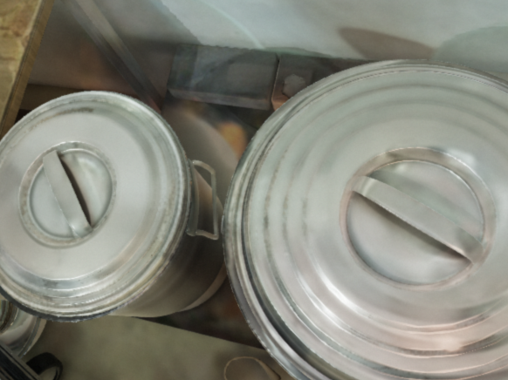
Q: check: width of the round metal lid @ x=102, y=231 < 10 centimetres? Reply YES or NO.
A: NO
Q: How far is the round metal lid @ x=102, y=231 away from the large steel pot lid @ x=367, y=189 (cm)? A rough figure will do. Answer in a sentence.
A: Measured in 3D, the distance from the round metal lid @ x=102, y=231 to the large steel pot lid @ x=367, y=189 is 31 centimetres.
